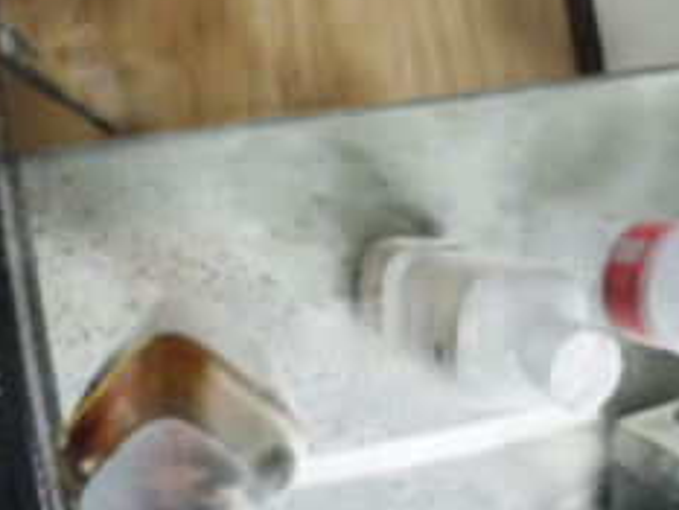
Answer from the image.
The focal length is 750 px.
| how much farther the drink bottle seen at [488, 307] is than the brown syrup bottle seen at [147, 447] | 121 mm |
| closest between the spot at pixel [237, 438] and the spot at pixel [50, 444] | The spot at pixel [237, 438] |
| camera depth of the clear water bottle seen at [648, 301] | 338 mm |
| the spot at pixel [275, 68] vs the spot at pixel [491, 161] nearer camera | The spot at pixel [491, 161] |
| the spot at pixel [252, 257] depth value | 445 mm |
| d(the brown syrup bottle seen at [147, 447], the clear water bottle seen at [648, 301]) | 254 mm |
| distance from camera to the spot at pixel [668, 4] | 1086 mm |
